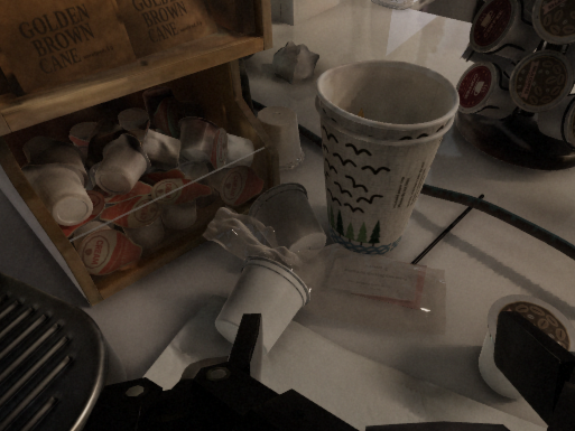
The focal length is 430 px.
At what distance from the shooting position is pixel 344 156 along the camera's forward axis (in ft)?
0.871

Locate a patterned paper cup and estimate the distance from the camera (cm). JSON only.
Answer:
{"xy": [367, 167], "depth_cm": 26.2}

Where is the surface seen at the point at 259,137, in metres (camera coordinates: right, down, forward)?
(-0.021, -0.061, 0.347)

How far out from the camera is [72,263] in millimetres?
274

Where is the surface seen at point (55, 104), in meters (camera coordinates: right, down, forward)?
(-0.111, -0.053, 0.224)

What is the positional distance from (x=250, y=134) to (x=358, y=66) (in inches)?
4.07

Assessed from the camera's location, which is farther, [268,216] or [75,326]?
[268,216]

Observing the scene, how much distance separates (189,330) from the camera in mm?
272

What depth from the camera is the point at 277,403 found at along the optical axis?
0.287 feet

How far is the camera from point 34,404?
206 millimetres

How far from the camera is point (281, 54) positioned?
0.563 metres

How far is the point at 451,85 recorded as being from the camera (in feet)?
0.879

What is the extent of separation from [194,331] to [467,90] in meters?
0.337

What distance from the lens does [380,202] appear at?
0.921 ft

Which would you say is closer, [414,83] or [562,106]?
[414,83]

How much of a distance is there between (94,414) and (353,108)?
26.8cm

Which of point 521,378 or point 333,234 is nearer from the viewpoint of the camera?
point 521,378

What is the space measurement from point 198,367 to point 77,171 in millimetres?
243
